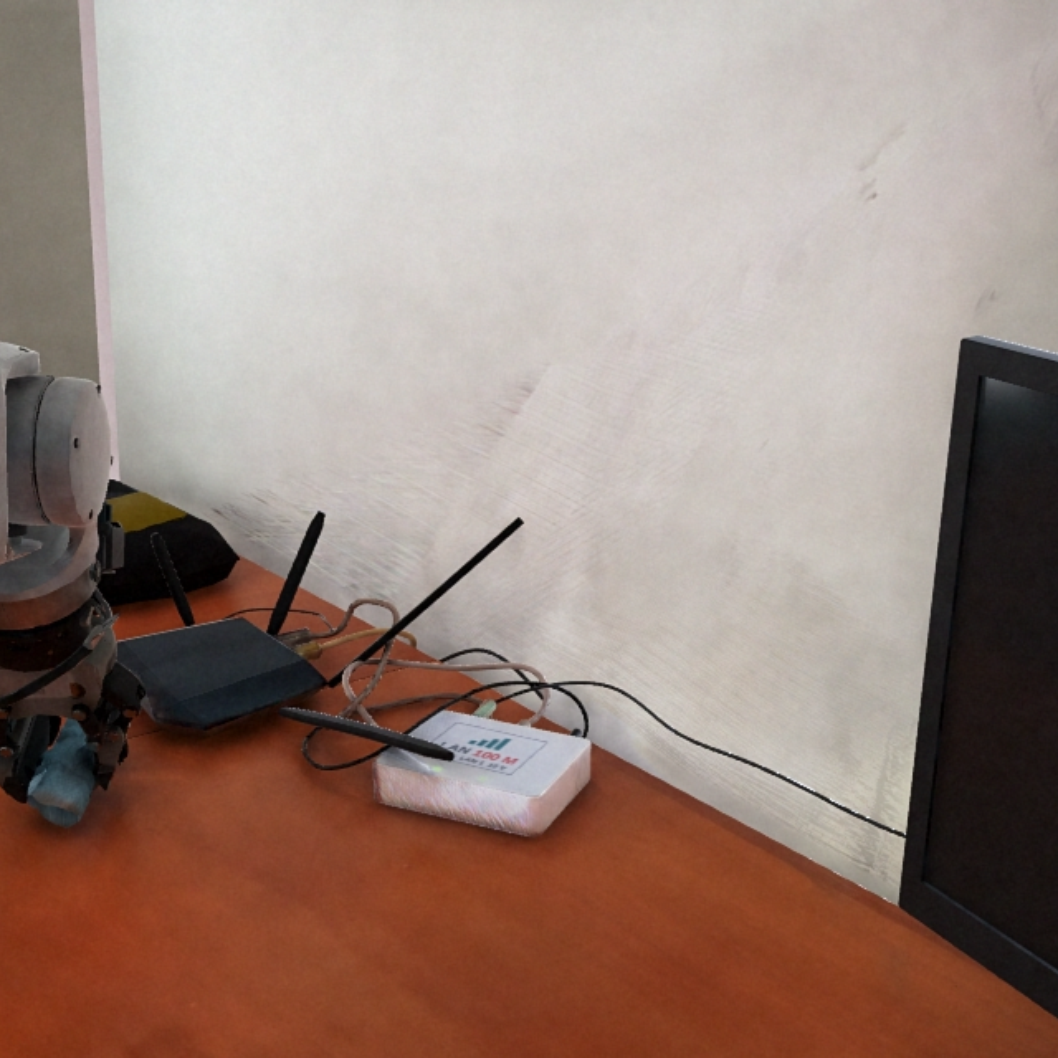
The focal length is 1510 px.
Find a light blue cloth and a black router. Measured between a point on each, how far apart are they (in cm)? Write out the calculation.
Light blue cloth: at (60, 804), depth ≈ 87.1 cm
Black router: at (228, 657), depth ≈ 109.6 cm
Gap across the image ≈ 7.2 cm
Depth gap = 109.6 - 87.1 = 22.5 cm
Total distance = sqrt(gap across the image^2 + depth gap^2) = sqrt(7.2^2 + 22.5^2) = 23.6 cm
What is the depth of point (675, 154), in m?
0.93
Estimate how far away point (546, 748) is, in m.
0.98
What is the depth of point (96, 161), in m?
1.73
